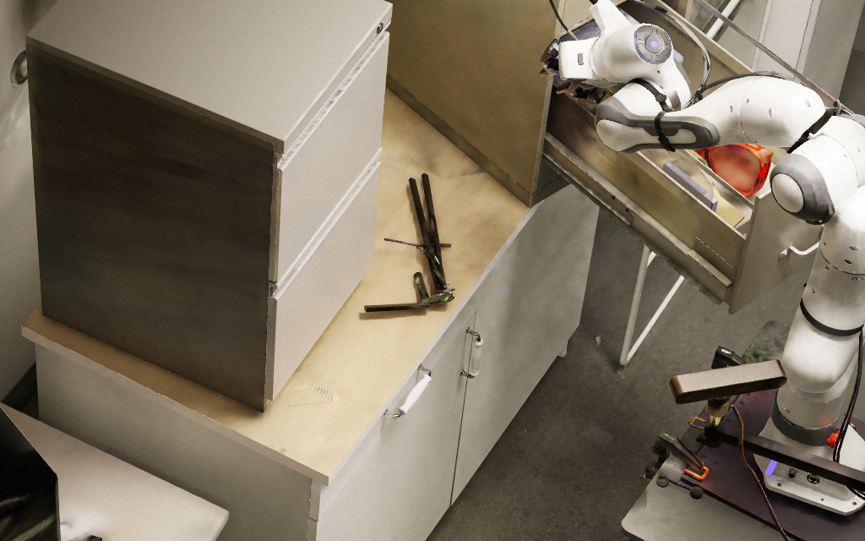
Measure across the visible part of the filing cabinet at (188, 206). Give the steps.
True size ≈ 60.1 cm
Opposite edges: (35, 206), (377, 206)
Size in pixels = 377 - 35 = 342 px
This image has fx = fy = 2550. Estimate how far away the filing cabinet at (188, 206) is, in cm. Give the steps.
Distance from the camera = focal length × true size / size in pixels = 2550 × 60.1 / 342 = 448.1 cm
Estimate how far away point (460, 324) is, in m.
4.84
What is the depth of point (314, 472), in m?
4.41
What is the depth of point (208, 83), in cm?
405.6
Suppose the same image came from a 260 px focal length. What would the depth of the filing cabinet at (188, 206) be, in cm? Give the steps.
Distance from the camera = focal length × true size / size in pixels = 260 × 60.1 / 342 = 45.7 cm
